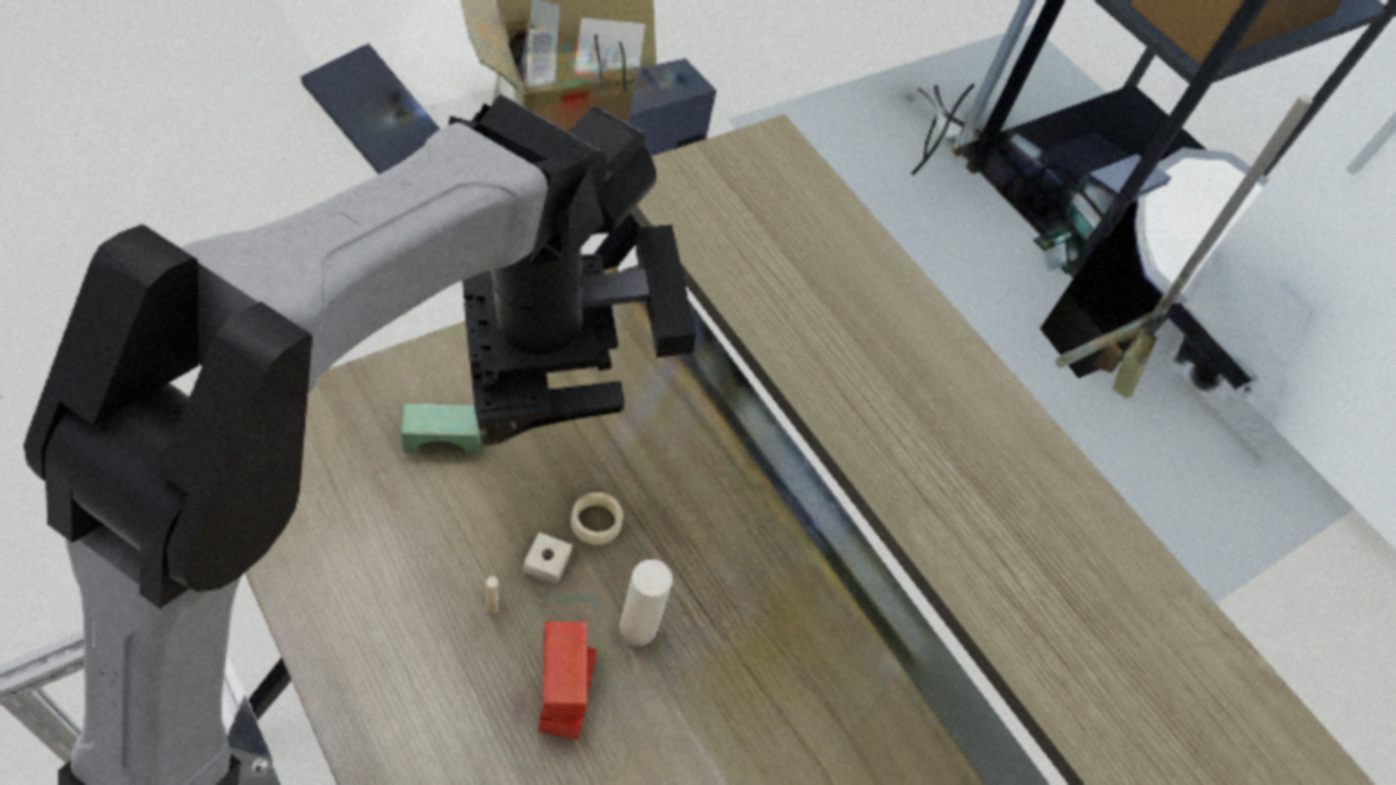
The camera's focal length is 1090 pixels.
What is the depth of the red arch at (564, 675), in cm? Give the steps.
Actual span ≈ 6.5 cm
Edges: (564, 621), (564, 717)
Apparent span = 717 - 621 = 96 px
Depth = focal length × actual span / apparent span = 1090 × 6.5 / 96 = 73.8 cm
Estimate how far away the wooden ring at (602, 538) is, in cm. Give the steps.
Actual span ≈ 4.2 cm
Edges: (570, 518), (623, 518)
Apparent span = 623 - 570 = 53 px
Depth = focal length × actual span / apparent span = 1090 × 4.2 / 53 = 86.4 cm
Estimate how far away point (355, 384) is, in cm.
91.9
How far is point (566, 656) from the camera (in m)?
0.75
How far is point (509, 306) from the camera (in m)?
0.69
